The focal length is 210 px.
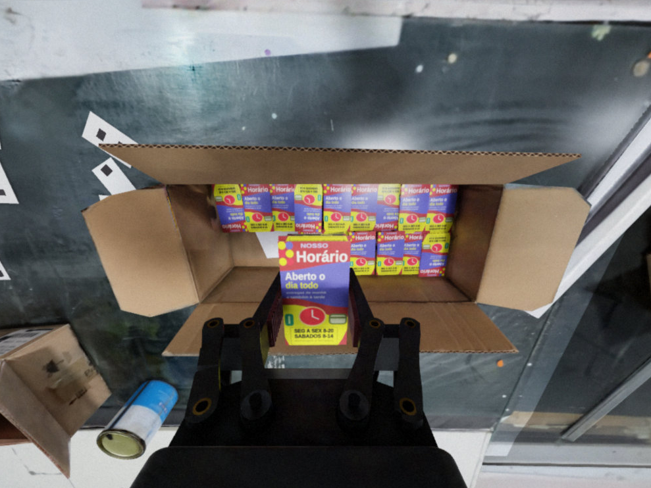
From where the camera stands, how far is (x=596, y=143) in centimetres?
38.7

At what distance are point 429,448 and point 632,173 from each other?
0.65 meters

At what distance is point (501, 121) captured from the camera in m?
0.37

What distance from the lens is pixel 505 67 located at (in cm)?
34.8

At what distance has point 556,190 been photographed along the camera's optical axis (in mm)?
260

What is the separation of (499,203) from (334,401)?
329 mm

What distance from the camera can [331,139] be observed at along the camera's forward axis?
1.261 feet

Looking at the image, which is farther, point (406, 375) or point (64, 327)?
point (64, 327)

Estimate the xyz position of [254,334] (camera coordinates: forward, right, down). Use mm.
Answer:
(109, -37, 46)

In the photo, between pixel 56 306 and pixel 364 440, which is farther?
pixel 56 306

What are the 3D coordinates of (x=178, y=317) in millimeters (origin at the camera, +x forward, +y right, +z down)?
(518, -363, 179)

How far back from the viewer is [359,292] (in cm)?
15.4

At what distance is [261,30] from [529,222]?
48.3 centimetres

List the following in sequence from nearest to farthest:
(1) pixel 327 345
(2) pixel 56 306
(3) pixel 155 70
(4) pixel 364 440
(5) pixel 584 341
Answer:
(4) pixel 364 440
(1) pixel 327 345
(3) pixel 155 70
(2) pixel 56 306
(5) pixel 584 341

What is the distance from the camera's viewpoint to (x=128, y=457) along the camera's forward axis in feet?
1.66

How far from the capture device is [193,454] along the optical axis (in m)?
0.06

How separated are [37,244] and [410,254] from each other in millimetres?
788
